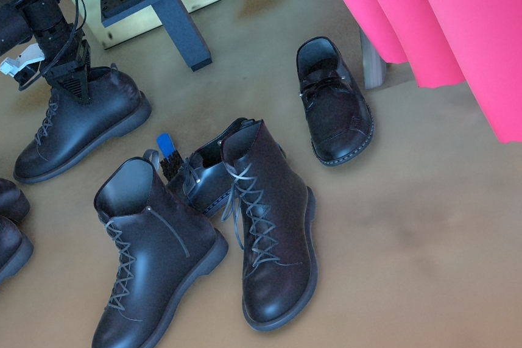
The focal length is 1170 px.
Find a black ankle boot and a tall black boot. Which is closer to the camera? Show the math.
Black ankle boot: pixel (47, 159), depth ≈ 200.2 cm
Tall black boot: pixel (162, 270), depth ≈ 157.0 cm
Compare the depths: 157.0 < 200.2
Answer: tall black boot
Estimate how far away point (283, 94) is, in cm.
186.9
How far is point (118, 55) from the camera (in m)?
2.24
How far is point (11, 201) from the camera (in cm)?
192.2
